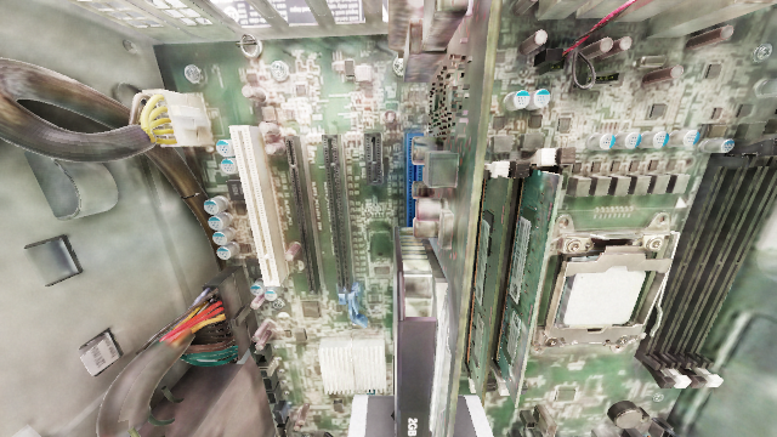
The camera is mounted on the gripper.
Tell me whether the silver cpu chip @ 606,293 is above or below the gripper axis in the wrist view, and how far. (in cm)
0.6 centimetres up
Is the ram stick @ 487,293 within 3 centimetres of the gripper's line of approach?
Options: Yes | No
No
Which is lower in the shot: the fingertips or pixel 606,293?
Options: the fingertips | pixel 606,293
the fingertips
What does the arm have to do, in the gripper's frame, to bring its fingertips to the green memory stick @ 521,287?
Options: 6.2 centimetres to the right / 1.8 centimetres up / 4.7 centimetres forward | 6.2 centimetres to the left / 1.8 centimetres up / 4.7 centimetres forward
6.2 centimetres to the right / 1.8 centimetres up / 4.7 centimetres forward
